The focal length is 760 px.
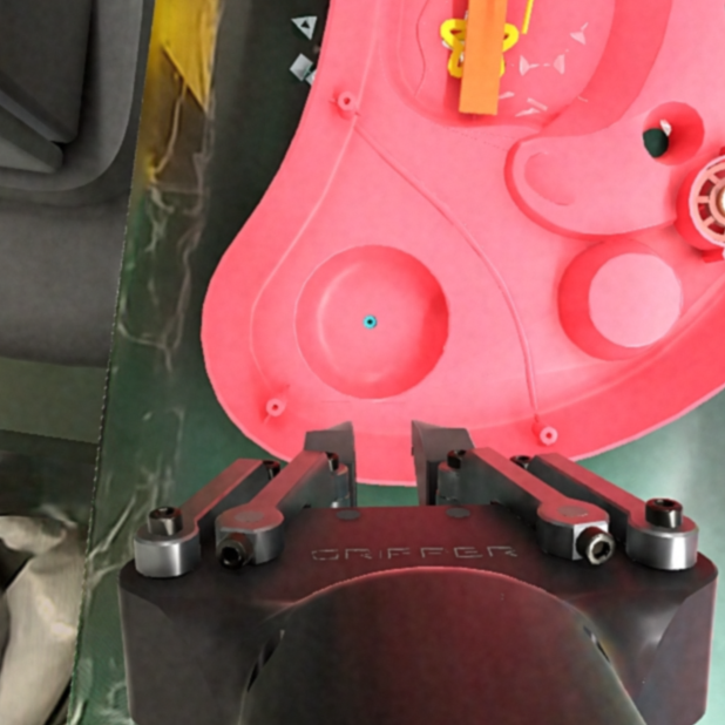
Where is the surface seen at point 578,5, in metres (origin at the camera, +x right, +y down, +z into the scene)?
(0.076, -0.126, 0.275)

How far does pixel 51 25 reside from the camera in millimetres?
522

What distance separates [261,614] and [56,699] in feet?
1.798

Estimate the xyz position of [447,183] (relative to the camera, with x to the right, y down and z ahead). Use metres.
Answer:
(0.030, -0.062, 0.269)

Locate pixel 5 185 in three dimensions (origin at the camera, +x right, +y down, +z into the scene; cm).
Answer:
(-30.2, -14.9, 63.5)

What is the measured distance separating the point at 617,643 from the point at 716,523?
21.8 centimetres

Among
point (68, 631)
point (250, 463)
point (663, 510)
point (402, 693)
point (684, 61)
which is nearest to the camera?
point (402, 693)

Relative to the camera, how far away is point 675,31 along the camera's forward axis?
26.6cm

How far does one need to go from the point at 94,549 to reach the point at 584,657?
254mm

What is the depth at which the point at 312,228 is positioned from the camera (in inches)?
10.50

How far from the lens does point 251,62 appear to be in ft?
0.925

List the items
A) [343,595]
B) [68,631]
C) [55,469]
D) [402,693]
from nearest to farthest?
[402,693] → [343,595] → [68,631] → [55,469]

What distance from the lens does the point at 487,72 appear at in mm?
267

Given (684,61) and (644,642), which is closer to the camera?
(644,642)

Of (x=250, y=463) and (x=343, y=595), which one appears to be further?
(x=250, y=463)

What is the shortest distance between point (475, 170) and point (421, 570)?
204mm

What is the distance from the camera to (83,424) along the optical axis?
3.238 feet

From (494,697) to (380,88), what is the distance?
9.17 inches

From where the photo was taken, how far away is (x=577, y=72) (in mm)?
277

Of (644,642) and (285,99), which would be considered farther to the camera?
(285,99)

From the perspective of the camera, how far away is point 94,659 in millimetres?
298

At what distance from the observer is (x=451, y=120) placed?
27.3cm

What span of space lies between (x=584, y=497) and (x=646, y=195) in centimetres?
16.8
